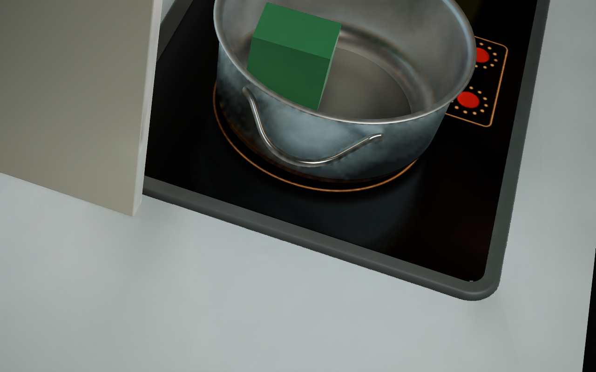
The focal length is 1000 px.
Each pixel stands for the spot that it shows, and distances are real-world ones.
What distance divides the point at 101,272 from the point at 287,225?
8.4 centimetres

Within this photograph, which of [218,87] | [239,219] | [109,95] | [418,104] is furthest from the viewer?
[418,104]

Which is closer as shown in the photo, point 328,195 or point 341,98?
point 328,195

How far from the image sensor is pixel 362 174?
0.455m

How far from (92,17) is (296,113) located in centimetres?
10.4

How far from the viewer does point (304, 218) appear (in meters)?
0.449

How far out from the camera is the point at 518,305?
0.442 m

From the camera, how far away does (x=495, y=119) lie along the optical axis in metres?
0.511

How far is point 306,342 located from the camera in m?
0.412

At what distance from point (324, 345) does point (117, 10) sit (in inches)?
6.28

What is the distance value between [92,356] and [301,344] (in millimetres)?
84

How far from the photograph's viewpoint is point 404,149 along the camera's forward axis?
45.2 centimetres

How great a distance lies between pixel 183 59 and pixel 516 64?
180 millimetres

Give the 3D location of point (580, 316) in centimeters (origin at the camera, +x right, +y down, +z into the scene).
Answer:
(12.5, 5.8, 44.4)

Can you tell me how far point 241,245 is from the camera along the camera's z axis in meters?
0.438

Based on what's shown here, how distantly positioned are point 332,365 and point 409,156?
4.29 inches

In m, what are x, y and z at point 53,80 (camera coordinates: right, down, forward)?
(-0.095, -0.041, 0.389)

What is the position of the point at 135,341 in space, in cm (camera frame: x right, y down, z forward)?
(-6.5, 6.2, 40.0)

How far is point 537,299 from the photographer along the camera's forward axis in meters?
0.446

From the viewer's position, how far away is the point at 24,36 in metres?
0.375

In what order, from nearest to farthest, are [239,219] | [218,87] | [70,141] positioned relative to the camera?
1. [70,141]
2. [239,219]
3. [218,87]

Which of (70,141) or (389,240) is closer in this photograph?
(70,141)

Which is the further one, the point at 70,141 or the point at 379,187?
the point at 379,187
